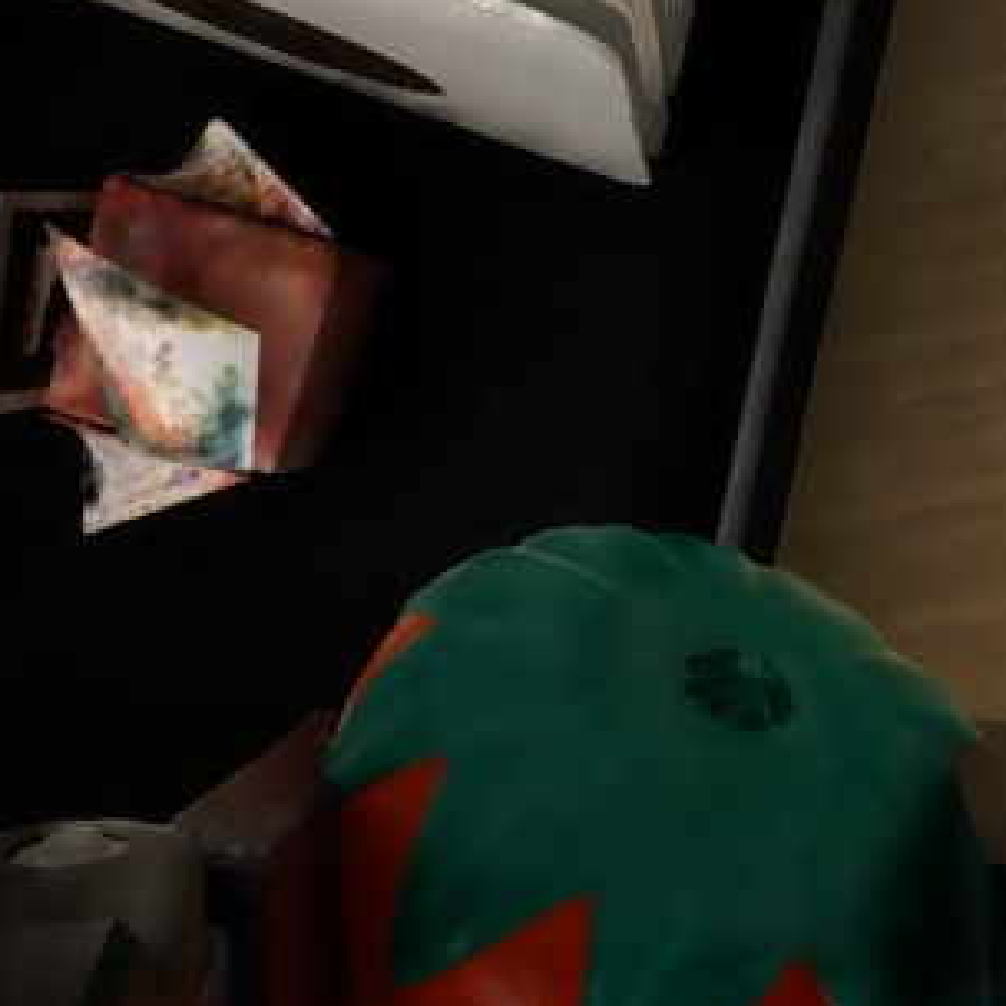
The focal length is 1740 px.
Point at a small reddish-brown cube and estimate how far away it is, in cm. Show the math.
Location: (167, 332)
Endpoints: (122, 172), (231, 486)
Apparent size = sqrt((231 - 122)^2 + (486 - 172)^2) = 332 px
Actual size ≈ 3.9 cm
Distance = focal length * actual size / apparent size = 1740 * 3.9 / 332 = 20.4 cm
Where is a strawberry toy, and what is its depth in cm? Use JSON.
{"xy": [732, 944], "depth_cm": 9.3}
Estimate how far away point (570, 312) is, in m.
0.234
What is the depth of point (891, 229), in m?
0.243
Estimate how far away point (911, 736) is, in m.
0.110
